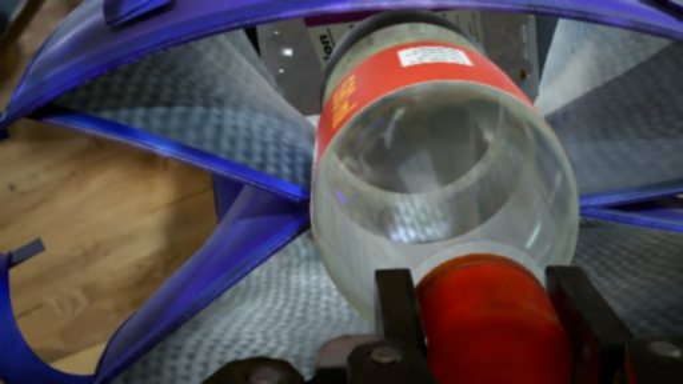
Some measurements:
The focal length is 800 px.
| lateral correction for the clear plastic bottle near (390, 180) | Left. |
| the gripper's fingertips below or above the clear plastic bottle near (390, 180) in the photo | Below. |
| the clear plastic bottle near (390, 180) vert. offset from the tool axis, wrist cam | 2.2 cm up. |
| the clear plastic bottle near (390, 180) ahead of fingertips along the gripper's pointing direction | 2.1 cm. |
